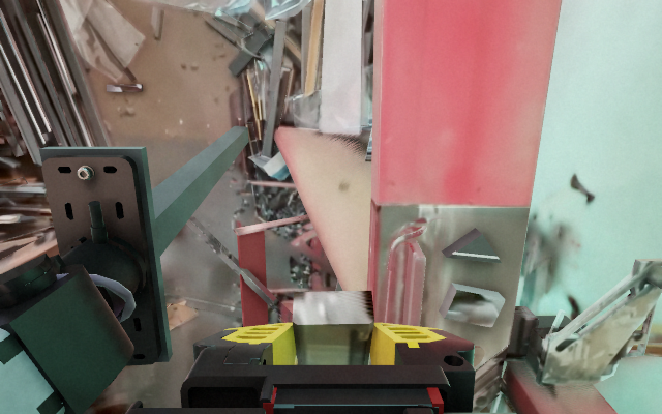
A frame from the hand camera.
Is the grey wedge at (461,246) located at the right of the gripper, in this picture?
A: No
B: Yes
B
find the forward offset of the grey wedge at (461,246) from the fingertips along the tool axis
A: 90 millimetres
B: 375 millimetres
C: 44 millimetres
D: 184 millimetres
D
